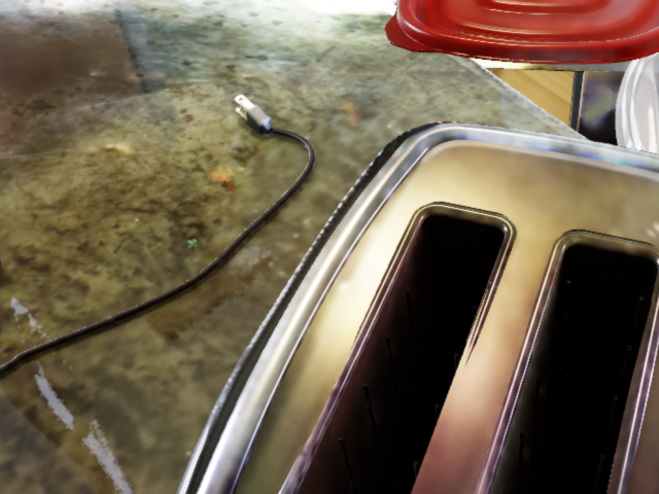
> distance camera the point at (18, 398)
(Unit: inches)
19.2 in
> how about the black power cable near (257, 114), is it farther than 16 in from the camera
yes
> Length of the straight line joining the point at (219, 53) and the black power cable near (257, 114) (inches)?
4.8 in
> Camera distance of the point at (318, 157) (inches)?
23.8 in
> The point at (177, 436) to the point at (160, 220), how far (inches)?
7.1 in
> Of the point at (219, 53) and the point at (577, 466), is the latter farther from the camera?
no
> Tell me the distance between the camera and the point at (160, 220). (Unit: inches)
22.8 in
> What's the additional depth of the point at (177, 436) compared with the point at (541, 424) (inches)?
4.3 in
